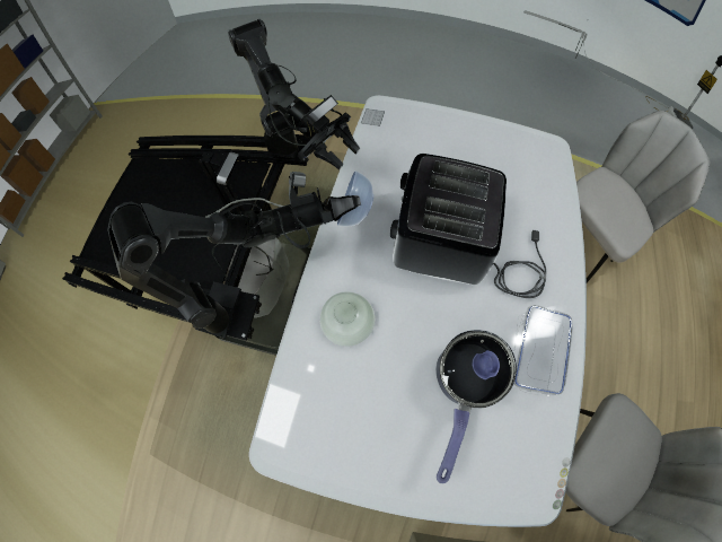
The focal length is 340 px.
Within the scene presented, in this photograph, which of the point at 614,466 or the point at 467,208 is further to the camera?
the point at 614,466

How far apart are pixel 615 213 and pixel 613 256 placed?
20.2 centimetres

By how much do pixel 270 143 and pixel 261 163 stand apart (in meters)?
0.126

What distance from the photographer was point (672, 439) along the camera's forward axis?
75.7 centimetres

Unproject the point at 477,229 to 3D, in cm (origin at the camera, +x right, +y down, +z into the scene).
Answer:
(25.3, -8.9, 69.8)

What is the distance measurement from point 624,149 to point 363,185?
1.392m

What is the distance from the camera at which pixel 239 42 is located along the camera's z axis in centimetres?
68.7

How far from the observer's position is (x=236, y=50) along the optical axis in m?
0.730

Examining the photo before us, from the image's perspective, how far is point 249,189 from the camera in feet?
3.414

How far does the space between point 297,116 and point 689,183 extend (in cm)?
163.2

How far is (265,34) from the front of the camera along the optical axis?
2.325 ft

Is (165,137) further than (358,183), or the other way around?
(165,137)

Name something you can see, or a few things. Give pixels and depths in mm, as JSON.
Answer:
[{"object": "blue bowl", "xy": [359, 180], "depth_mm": 698}, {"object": "chair", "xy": [646, 193], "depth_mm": 1204}, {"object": "cookware", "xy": [483, 364], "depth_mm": 618}, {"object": "green bowl", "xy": [350, 322], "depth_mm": 728}, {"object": "clear rectangular kitchenware", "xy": [544, 326], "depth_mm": 689}, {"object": "dark blue saucepan", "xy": [463, 409], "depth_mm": 626}]

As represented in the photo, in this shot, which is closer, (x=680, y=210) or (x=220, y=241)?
(x=220, y=241)

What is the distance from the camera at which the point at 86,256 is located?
96.4 cm

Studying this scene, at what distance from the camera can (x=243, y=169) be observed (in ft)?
3.537

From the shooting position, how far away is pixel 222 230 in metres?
0.558

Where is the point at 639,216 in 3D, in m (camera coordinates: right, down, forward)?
(1.315, -0.259, 1.198)
